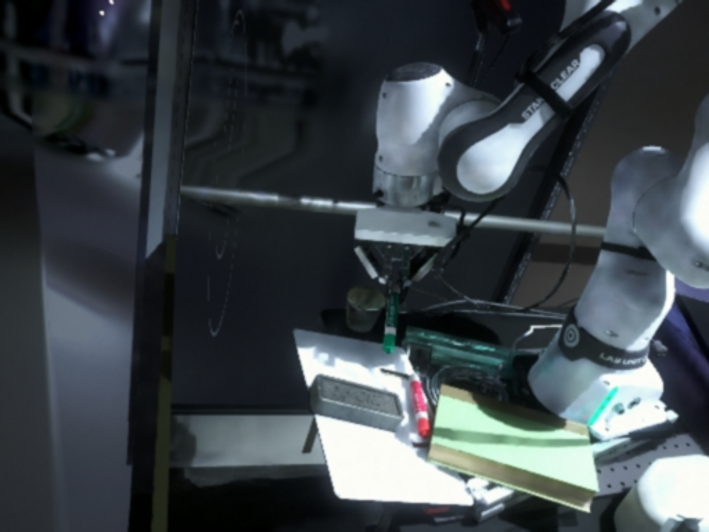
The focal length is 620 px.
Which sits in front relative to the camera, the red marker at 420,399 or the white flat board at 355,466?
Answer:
white flat board
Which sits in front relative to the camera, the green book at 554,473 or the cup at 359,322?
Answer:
green book
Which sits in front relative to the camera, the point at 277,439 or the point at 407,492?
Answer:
point at 407,492
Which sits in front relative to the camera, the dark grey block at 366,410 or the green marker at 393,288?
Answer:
dark grey block
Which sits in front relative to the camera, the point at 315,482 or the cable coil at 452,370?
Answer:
cable coil at 452,370
